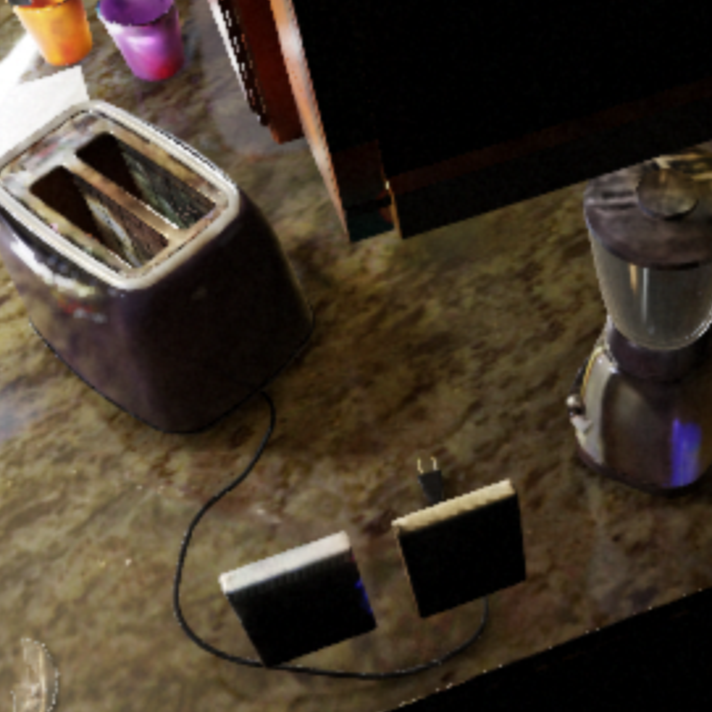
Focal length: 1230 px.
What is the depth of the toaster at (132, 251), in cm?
102.0
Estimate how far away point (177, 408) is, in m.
1.013
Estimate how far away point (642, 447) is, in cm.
94.5
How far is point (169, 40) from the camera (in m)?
1.291
